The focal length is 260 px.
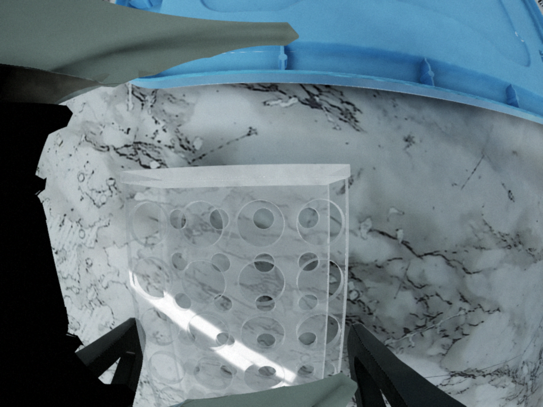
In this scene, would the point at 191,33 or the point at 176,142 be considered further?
the point at 176,142

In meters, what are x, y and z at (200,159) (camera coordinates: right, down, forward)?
(-0.032, -0.020, 0.113)

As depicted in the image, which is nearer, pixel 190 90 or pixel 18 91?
pixel 18 91

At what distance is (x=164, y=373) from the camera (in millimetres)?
113

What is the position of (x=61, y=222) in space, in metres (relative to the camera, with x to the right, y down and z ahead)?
(-0.120, 0.011, 0.114)

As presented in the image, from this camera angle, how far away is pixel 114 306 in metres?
0.113

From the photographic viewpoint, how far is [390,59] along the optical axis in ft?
0.358

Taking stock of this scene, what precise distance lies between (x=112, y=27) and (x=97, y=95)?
0.468 ft

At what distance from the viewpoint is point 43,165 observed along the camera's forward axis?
0.114m

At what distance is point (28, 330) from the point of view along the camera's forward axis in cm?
1.1

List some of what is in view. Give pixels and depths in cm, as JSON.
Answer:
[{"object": "clear test tube rack", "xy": [229, 197], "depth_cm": 8.0}]

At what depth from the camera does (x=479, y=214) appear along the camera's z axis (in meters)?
0.112

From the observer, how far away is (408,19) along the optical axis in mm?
103

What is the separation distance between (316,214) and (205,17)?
4.38 inches

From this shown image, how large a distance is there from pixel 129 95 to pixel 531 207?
25.7 cm

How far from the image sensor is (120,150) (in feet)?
0.373

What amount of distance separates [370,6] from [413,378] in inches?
6.45
